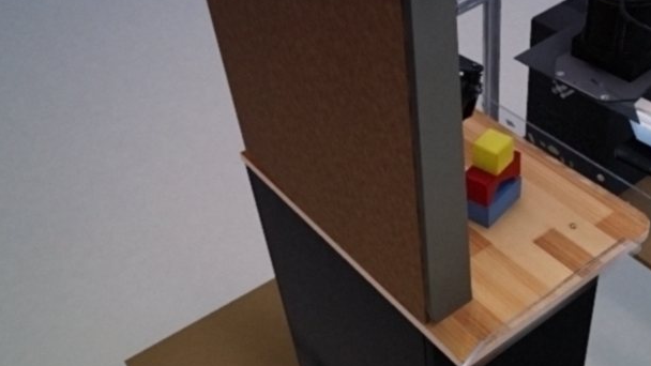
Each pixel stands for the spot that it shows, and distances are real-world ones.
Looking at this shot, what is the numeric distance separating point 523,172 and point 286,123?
266 millimetres

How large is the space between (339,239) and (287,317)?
37.7cm

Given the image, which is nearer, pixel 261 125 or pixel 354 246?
pixel 354 246

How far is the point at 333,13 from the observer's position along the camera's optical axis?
1.911 ft

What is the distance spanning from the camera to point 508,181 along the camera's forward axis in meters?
0.801

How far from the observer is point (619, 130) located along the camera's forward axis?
119.4 centimetres

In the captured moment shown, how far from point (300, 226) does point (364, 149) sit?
26.0 centimetres

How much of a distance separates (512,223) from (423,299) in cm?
15.8

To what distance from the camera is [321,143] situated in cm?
72.0

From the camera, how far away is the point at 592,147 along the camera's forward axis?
1211 mm

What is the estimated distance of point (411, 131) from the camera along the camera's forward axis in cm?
57.0

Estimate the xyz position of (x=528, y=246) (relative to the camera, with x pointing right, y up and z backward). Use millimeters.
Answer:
(198, -62, -772)

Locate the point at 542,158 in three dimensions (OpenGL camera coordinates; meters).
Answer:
(0.236, 0.026, -0.862)

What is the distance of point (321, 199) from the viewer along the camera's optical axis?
2.588 ft

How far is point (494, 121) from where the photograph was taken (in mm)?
920

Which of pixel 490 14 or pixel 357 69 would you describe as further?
pixel 490 14

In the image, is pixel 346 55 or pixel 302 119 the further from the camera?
pixel 302 119
